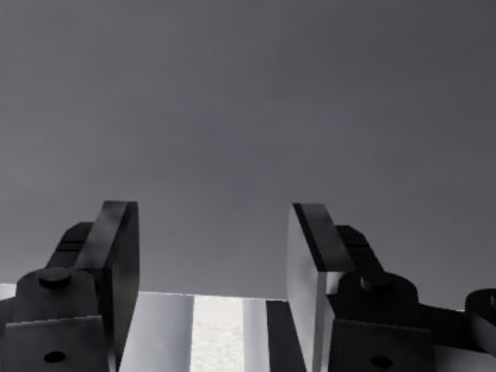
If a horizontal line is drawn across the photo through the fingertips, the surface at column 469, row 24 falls above it.
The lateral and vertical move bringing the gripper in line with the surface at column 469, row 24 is 9 cm right and 4 cm up.
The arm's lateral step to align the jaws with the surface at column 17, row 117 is 8 cm left.
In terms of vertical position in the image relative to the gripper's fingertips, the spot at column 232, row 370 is further down.
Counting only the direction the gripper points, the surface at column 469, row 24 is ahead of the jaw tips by 11 cm.
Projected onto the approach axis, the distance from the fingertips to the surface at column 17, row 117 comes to 13 cm.
